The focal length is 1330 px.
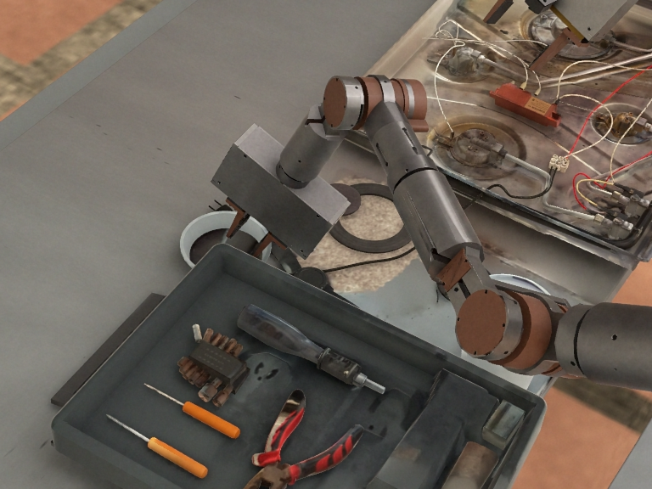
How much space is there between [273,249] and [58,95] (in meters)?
0.80

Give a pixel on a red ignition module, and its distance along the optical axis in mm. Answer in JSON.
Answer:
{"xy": [524, 104], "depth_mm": 1841}

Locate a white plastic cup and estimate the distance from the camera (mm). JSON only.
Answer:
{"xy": [204, 226], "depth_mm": 1671}

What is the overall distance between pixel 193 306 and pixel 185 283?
0.03m

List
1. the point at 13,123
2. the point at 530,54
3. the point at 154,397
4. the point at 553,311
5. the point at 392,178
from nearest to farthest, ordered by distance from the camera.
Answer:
the point at 553,311
the point at 392,178
the point at 154,397
the point at 530,54
the point at 13,123

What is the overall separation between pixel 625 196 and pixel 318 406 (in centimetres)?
54.1

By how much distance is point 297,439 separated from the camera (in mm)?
1412

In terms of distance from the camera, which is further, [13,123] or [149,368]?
[13,123]

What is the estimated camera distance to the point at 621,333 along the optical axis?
1.13m

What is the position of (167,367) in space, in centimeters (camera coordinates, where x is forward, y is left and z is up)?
(146.7, 17.4, -13.5)

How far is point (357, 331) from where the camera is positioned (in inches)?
59.41

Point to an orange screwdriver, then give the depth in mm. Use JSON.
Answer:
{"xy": [188, 466], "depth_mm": 1368}

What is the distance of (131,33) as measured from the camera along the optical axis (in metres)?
2.44

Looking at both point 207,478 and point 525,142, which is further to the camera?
point 525,142

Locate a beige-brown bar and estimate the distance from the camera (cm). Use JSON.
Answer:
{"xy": [475, 469], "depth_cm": 137.5}

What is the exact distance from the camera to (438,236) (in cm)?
125.8

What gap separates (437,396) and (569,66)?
2.183 feet

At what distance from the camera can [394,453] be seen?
1.38 m

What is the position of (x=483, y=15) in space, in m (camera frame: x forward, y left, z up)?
(2.031, -0.240, 0.348)

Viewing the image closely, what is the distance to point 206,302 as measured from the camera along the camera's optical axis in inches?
60.46

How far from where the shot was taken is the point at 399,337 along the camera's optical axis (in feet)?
4.87
